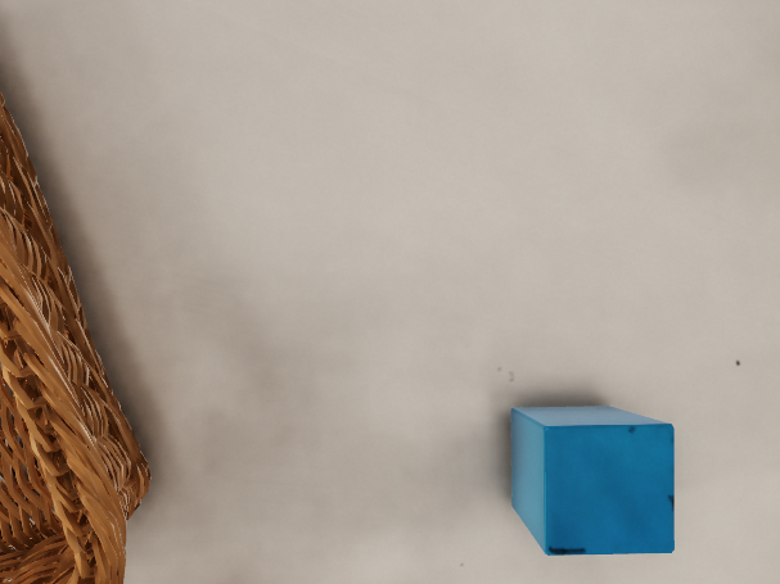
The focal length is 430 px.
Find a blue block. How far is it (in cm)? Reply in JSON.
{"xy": [609, 488], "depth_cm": 16.2}
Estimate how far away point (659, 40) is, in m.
0.208
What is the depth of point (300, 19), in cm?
20.6
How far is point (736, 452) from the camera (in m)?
0.212
